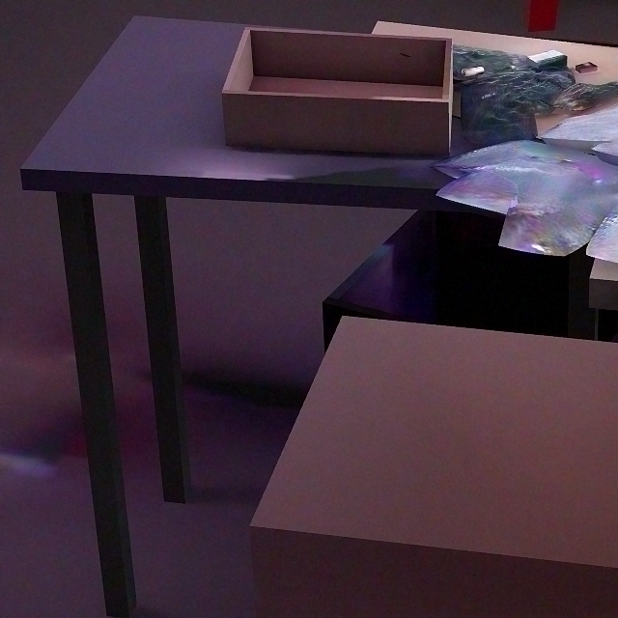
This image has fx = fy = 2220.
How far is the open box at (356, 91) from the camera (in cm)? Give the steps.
Physical size ≈ 29.4 cm
Opposite edges: (224, 86), (452, 95)
Size in pixels = √((452 - 224)² + (95 - 86)²) = 228 px
Distance from the camera = focal length × physical size / size in pixels = 2220 × 29.4 / 228 = 286.3 cm
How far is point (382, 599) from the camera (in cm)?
183.3
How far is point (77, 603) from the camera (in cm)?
327.8
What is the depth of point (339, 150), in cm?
283.0
